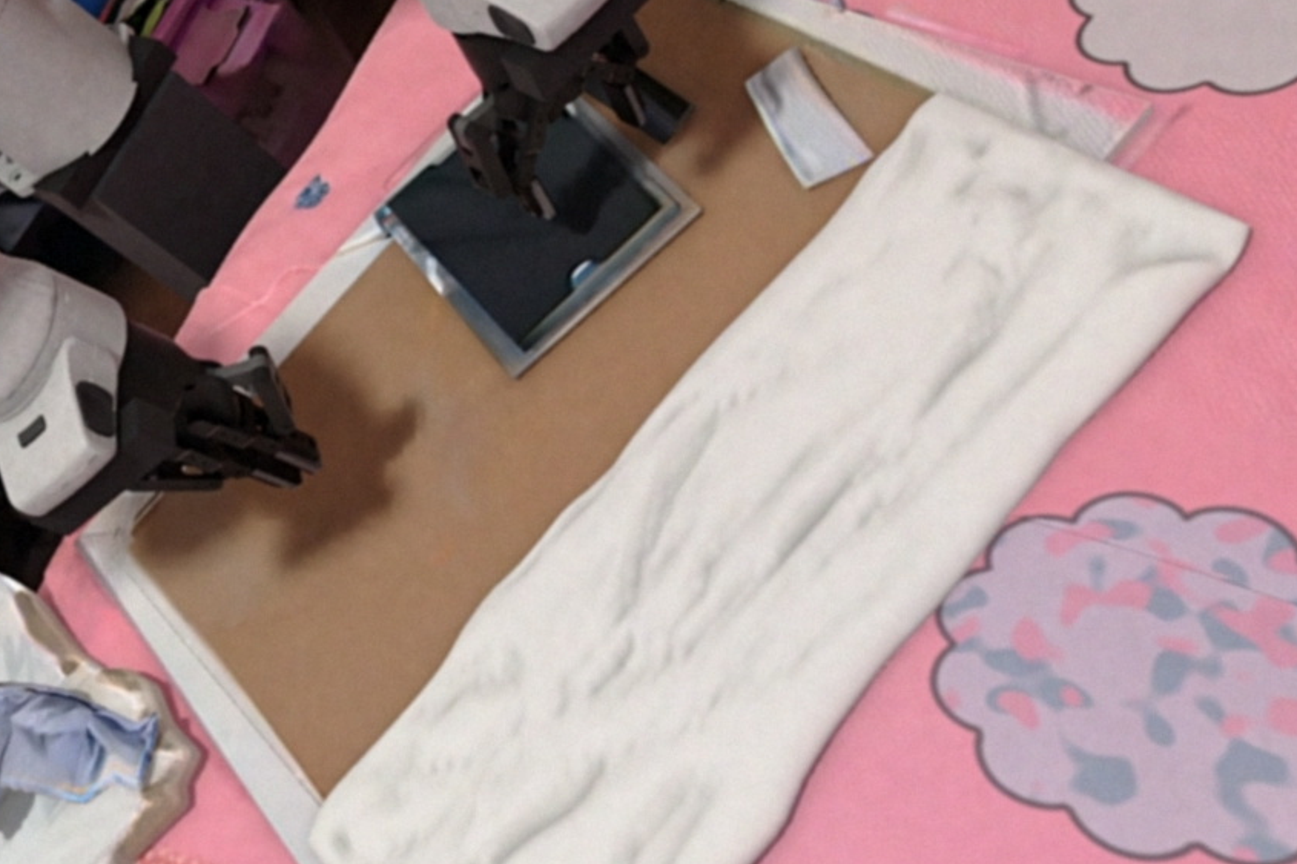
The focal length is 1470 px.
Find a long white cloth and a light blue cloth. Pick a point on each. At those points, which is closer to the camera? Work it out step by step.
Long white cloth: at (508, 826), depth ≈ 80.1 cm
Light blue cloth: at (92, 758), depth ≈ 94.4 cm
Depths: 80.1 < 94.4
Answer: long white cloth
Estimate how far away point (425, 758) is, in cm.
84.8
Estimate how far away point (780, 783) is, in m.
0.750
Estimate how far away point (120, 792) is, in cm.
93.2
